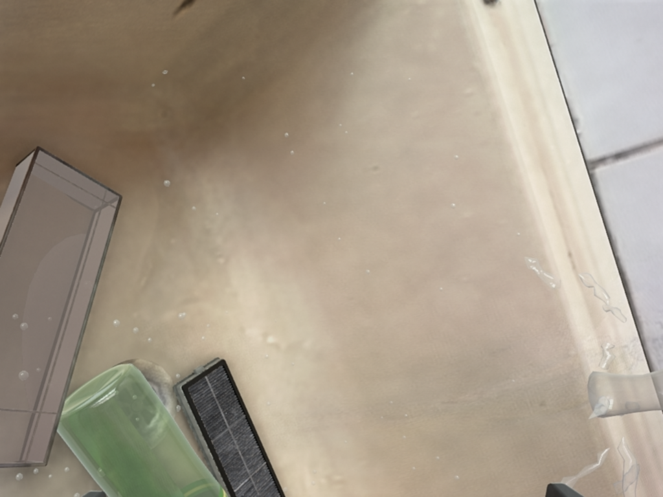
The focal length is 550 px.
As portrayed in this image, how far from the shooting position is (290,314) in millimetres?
463

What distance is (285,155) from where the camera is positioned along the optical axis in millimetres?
426

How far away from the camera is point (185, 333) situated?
452 millimetres

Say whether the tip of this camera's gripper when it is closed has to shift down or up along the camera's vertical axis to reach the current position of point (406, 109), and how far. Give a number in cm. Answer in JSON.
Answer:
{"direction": "up", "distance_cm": 14.4}

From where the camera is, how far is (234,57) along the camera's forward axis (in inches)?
16.24

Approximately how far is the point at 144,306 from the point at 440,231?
0.776 feet

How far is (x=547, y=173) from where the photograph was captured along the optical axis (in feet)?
1.136

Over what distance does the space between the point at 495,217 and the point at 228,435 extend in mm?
273

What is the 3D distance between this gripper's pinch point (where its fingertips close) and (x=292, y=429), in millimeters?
396

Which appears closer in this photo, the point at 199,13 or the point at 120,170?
the point at 199,13

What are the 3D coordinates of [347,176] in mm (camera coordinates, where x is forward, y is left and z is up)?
(400, -12, 52)

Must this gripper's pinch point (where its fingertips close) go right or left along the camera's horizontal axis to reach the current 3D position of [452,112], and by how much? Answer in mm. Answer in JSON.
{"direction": "right", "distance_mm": 78}

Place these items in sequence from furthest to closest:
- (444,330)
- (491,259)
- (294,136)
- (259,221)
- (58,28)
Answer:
(259,221)
(294,136)
(444,330)
(491,259)
(58,28)

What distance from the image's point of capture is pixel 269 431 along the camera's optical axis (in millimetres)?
482

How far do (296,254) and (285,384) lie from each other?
0.121 m

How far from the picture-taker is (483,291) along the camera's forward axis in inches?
14.33

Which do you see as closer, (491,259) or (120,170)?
(491,259)

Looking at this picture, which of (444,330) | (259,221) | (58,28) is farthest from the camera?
(259,221)

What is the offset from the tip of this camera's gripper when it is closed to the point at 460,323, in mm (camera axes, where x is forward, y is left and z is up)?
(273, -90, -1)

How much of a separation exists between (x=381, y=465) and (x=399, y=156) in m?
0.251

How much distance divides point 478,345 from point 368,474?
0.162 m

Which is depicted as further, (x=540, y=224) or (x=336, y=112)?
(x=336, y=112)

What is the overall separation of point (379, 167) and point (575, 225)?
134 millimetres

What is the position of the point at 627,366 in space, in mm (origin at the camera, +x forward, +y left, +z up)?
(356, -192, -77)

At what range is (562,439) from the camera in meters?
0.358

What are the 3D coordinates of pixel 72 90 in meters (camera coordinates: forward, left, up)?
(0.389, 0.184, 0.112)

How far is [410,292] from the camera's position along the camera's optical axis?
394 millimetres
